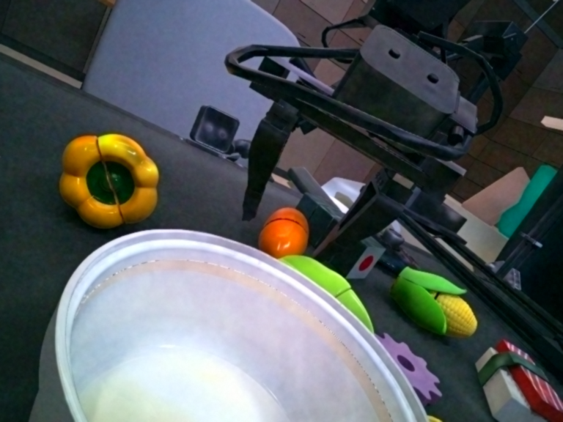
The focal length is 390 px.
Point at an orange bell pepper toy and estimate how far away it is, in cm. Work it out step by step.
Location: (121, 153)
Edge pixels: (119, 134), (148, 216)
Size in the image = sqrt((148 - 119)^2 + (216 - 134)^2) = 87 px
Actual size: about 4.7 cm
Distance = focal length * actual size / size in the image = 390 * 4.7 / 87 = 21.1 cm
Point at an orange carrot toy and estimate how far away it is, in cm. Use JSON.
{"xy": [297, 216], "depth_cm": 30.5}
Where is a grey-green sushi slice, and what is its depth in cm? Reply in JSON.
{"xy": [322, 217], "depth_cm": 37.5}
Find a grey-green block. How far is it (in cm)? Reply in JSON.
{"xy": [313, 202], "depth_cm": 38.5}
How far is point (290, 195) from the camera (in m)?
0.504
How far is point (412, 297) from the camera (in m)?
0.340
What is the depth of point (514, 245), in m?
0.772
